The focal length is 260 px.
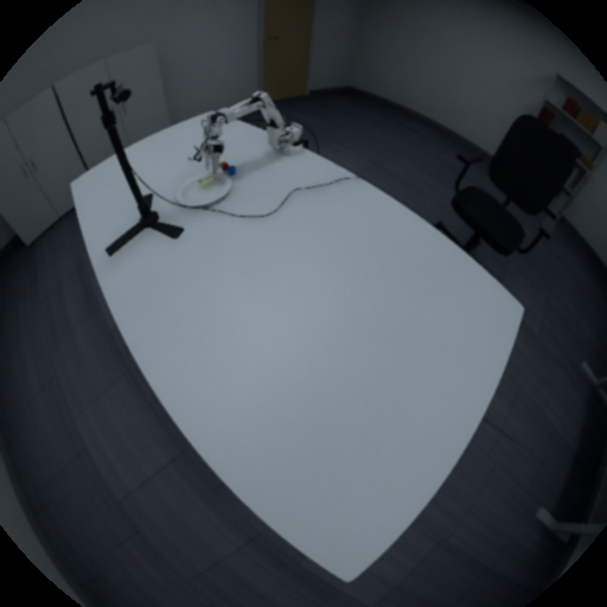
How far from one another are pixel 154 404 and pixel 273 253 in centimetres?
97.9

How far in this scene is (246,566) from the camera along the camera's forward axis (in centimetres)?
69.0

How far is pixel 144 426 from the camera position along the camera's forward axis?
3.161 ft

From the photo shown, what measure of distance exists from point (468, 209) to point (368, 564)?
1.522 metres

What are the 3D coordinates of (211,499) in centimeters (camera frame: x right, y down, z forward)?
(-39.7, 84.7, 84.3)

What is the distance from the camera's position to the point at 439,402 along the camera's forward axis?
43.1cm

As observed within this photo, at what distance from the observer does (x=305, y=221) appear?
2.075 ft

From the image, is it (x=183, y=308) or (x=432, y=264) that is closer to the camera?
(x=183, y=308)

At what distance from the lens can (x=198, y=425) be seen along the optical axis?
38.7cm

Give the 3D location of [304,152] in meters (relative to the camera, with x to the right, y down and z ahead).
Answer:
(0.002, -0.538, 0.814)

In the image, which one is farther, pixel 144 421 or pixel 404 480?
pixel 144 421

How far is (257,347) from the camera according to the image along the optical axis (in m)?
0.465

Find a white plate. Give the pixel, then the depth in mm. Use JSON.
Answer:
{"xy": [212, 192], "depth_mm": 672}

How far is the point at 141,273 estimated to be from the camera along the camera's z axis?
0.527m

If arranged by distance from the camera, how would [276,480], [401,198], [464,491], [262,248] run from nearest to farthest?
[276,480] → [262,248] → [464,491] → [401,198]

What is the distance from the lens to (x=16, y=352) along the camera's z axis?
0.988 meters

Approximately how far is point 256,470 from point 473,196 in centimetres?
167.3

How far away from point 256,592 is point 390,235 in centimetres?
152.9
